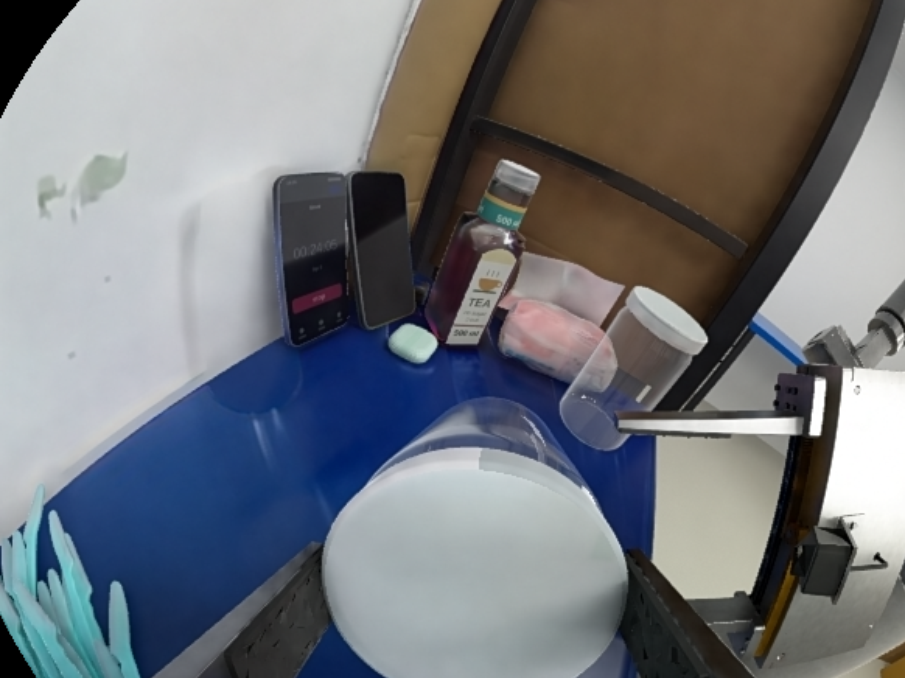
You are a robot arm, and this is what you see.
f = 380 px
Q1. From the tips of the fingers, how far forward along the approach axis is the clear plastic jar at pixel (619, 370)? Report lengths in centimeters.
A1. 23.5 cm

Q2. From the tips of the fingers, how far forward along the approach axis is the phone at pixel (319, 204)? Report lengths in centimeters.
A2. 19.1 cm

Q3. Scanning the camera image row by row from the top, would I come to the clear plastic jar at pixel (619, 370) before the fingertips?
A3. yes

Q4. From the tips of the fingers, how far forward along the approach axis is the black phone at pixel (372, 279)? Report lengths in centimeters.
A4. 26.8 cm

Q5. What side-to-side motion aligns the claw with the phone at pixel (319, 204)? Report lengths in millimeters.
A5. left by 145 mm

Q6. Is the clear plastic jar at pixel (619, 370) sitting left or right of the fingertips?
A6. right

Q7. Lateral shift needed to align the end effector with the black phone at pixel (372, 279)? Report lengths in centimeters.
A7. left by 11.7 cm

